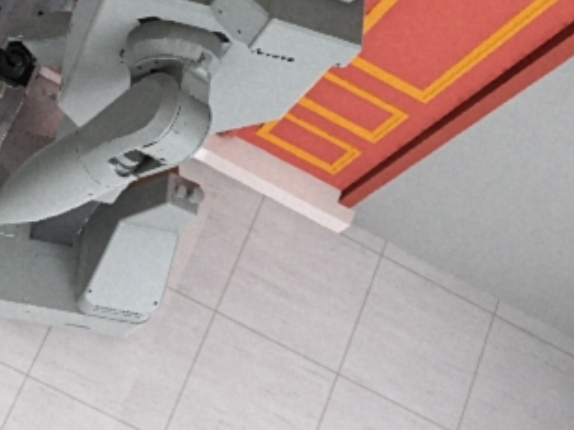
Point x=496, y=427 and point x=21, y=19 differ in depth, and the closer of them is point x=21, y=19.
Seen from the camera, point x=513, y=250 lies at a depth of 3.08 meters.
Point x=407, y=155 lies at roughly 2.80 meters from the camera.
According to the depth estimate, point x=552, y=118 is 2.47 meters from the camera.
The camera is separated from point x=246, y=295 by 3.04 meters.
